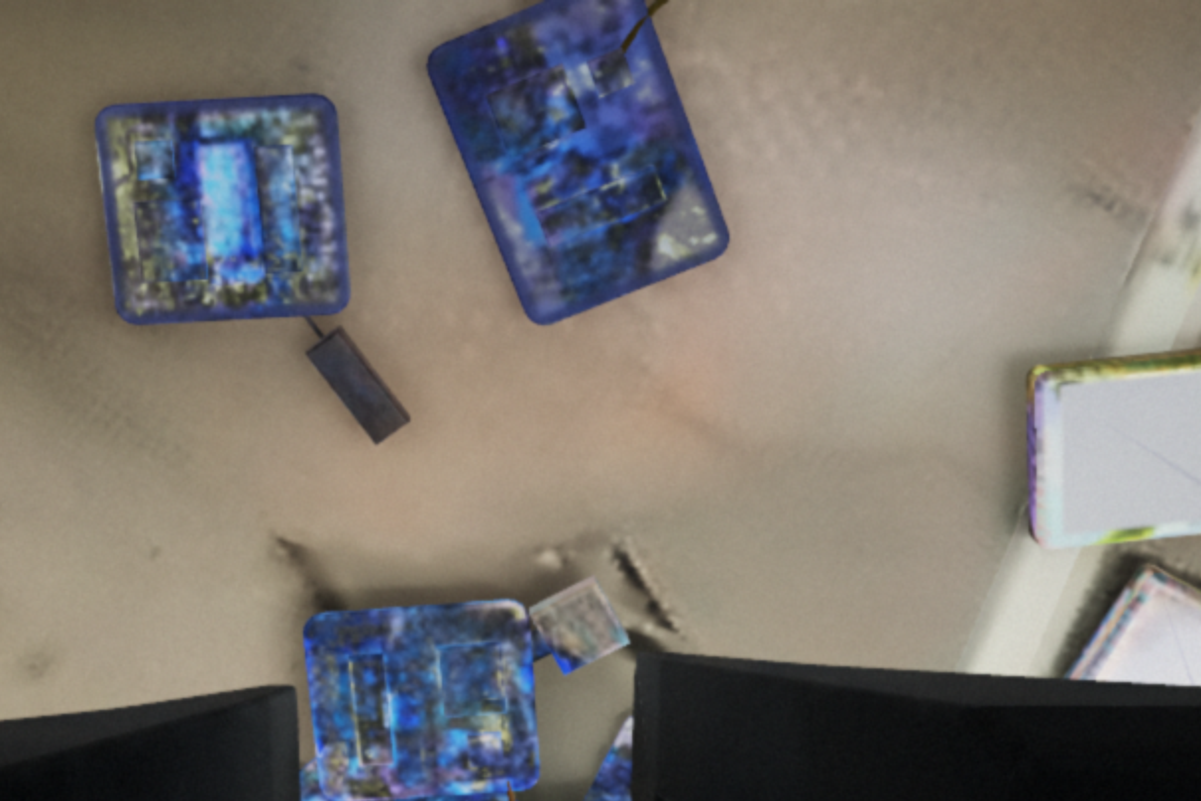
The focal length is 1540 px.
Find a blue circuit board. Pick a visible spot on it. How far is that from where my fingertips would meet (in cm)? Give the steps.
Where the fingertips would meet: at (465, 746), depth: about 12.6 cm
Blue circuit board: at (193, 189), depth: about 20.8 cm
Ahead = object depth - fingertip depth = 20.8 - 12.6 = 8.2 cm
Right of the fingertips: about -3.7 cm
Down from the fingertips: about -5.8 cm
Total distance = sqrt(ahead^2 + right^2 + down^2) = sqrt(8.2^2 + (-3.7)^2 + (-5.8)^2) = 10.7 cm
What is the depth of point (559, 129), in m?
0.206
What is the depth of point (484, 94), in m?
0.205
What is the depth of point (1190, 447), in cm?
21.5
